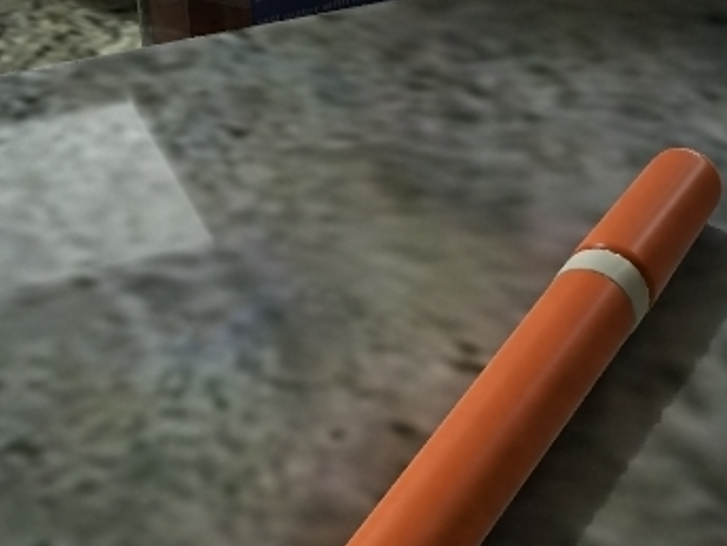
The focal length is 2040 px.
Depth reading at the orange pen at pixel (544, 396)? ~310 mm
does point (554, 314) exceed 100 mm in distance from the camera yep
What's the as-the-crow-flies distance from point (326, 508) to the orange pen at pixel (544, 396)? ~37 mm
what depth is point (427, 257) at ~365 mm
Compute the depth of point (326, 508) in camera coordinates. ~311 mm
